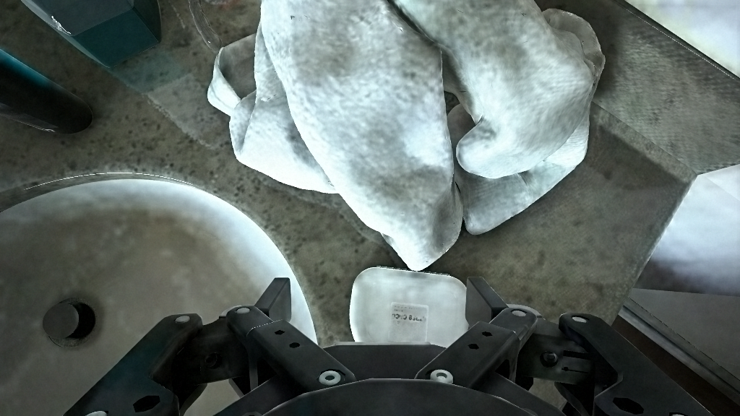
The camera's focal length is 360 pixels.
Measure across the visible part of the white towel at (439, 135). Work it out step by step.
Real size ~ 22.9 cm
Edges: (230, 135), (588, 135)
Apparent size = 588 - 230 = 358 px
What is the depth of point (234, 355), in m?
0.12
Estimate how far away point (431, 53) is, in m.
0.19
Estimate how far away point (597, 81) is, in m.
0.20
